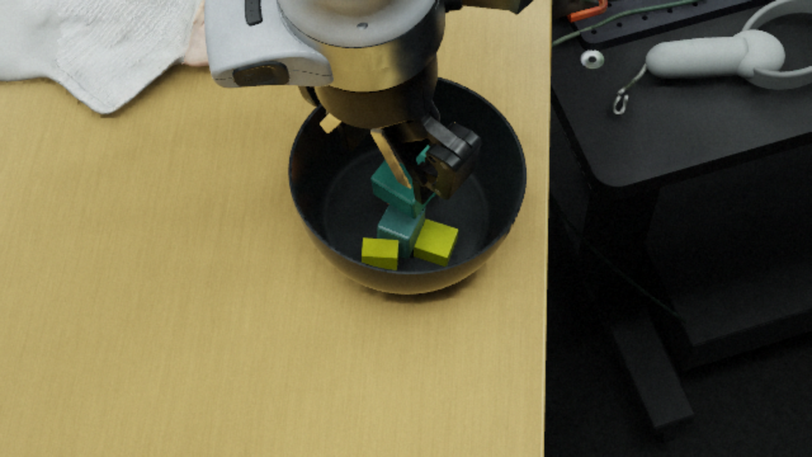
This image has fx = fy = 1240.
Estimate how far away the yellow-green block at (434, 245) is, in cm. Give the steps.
Physical span ≈ 3.0 cm
Endpoints: (429, 261), (442, 223)
Span in the image = sqrt((442 - 429)^2 + (261 - 223)^2) = 40 px
Depth = focal length * physical span / span in the image = 1240 * 3.0 / 40 = 93.0 cm
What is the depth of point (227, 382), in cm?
87.6
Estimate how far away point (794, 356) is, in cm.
201.1
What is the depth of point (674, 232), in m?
1.875
